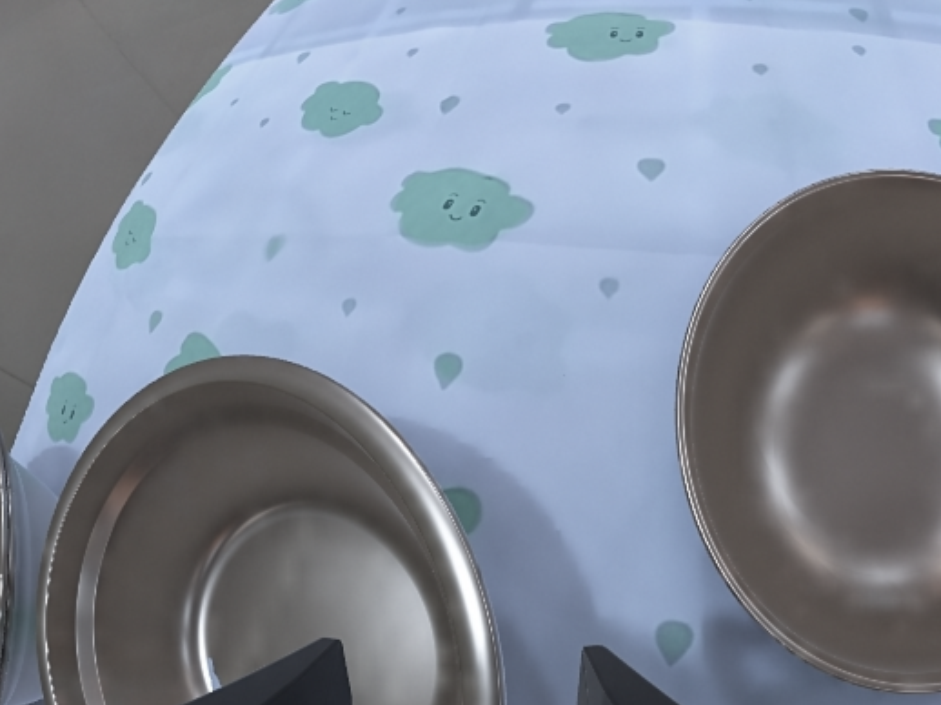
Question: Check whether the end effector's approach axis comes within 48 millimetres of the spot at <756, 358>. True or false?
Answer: False.

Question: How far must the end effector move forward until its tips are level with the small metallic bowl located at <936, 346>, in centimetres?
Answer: Looks like 8 centimetres.

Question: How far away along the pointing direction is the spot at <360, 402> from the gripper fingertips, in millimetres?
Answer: 71 millimetres.

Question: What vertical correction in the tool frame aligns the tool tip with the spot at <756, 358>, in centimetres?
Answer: Move the gripper 3 centimetres up.

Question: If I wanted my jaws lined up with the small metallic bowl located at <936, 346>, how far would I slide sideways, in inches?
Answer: 6 inches to the right or so.

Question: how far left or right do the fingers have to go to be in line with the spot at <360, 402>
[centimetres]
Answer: It comes to 3 centimetres to the left.

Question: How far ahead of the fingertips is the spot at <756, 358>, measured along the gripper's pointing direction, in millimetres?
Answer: 89 millimetres forward.

